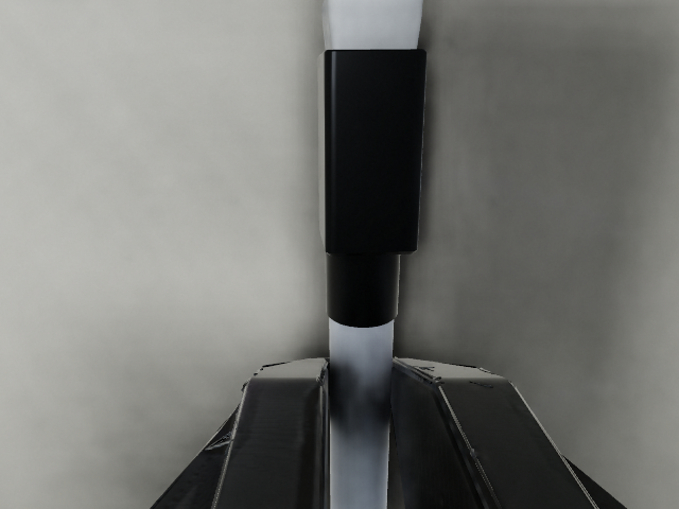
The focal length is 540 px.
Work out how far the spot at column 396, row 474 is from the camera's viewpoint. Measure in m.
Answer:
approx. 0.09 m
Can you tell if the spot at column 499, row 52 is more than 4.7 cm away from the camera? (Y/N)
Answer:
Y
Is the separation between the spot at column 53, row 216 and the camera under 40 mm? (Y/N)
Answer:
N
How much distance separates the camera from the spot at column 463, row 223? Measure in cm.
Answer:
approx. 8 cm
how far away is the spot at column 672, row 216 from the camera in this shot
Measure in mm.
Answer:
approx. 83 mm
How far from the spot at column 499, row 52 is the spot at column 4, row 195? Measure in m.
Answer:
approx. 0.07 m
